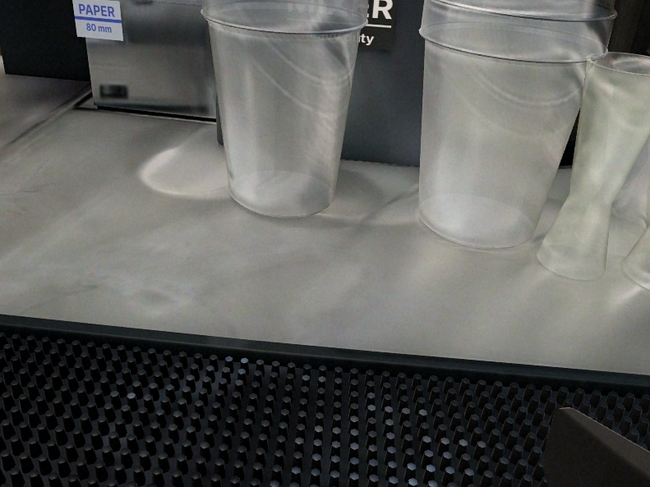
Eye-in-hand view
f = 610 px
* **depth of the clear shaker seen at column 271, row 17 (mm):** 296
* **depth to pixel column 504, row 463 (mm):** 210
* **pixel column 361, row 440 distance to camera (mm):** 223
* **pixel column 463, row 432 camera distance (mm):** 222
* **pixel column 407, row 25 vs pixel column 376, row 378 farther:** pixel column 407, row 25
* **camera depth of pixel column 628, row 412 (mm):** 244
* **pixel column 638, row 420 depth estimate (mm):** 238
